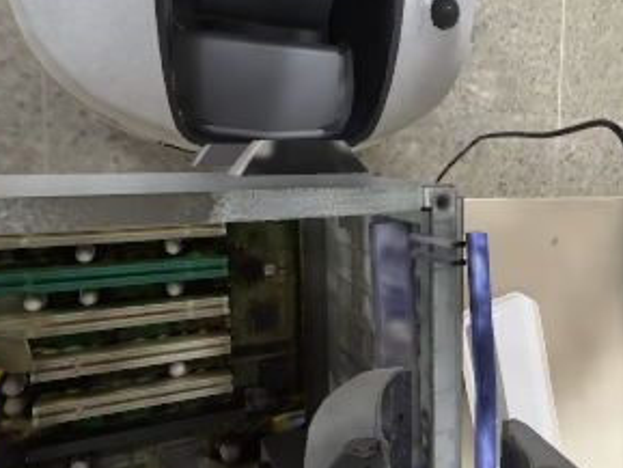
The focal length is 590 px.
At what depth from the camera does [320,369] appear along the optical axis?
1.200 ft

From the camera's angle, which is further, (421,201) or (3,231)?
(421,201)

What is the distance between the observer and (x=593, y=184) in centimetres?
134.8

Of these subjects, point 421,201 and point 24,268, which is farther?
point 24,268

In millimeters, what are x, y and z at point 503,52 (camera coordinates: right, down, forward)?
(423, -402, 1233)

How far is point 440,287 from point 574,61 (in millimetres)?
1298

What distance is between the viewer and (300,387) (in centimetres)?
35.2

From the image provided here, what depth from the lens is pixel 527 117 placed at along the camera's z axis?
1.270m

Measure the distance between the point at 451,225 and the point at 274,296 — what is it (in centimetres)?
15.6

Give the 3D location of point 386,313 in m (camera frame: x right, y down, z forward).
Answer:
(0.028, 0.029, 0.214)

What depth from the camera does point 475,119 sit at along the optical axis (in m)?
1.234

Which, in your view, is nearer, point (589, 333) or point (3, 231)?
point (3, 231)

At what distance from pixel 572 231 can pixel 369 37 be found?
512 mm

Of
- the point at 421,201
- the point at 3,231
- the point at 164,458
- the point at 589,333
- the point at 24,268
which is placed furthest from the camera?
the point at 589,333

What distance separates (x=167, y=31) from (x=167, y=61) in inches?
1.35

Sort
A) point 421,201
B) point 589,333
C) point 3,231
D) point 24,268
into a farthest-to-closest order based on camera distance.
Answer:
point 589,333 → point 24,268 → point 421,201 → point 3,231

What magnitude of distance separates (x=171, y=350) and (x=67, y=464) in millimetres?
71

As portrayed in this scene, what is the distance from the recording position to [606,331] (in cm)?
45.9

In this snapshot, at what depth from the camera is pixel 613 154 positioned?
1355 mm

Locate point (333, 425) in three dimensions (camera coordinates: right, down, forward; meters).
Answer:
(0.006, 0.046, 0.147)

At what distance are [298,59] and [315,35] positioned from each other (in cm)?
13.6

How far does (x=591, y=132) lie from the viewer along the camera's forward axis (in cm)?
132.8

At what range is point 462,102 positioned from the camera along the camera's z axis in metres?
1.220
